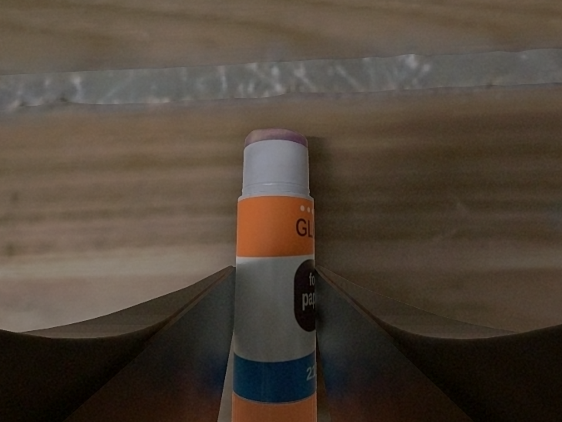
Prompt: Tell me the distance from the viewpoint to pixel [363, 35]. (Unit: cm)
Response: 15.3 cm

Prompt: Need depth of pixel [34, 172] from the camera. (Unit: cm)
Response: 14.1 cm

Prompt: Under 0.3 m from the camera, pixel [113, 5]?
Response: Yes

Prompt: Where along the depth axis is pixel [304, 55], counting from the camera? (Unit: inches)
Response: 5.9 in

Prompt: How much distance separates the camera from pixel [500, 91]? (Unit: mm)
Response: 148 mm

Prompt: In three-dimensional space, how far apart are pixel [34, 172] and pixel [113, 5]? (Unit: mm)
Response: 88 mm

